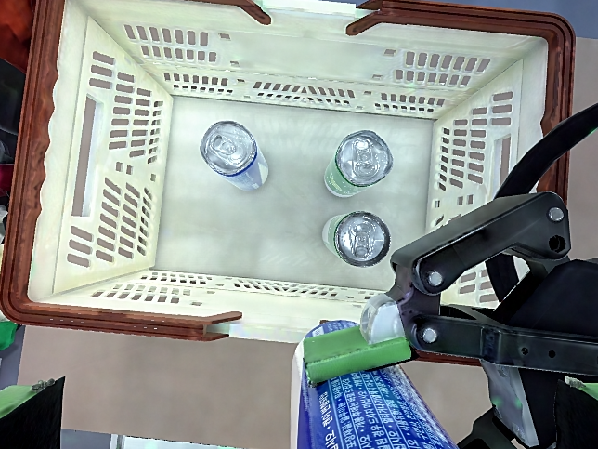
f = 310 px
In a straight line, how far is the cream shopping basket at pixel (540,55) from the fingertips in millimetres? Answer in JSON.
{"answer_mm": 301}
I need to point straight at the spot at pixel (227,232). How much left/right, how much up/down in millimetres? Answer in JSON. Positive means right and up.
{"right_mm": -96, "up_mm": 24}
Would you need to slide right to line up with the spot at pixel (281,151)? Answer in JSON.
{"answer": false}
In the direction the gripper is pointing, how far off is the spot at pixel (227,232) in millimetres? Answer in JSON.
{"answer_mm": 353}
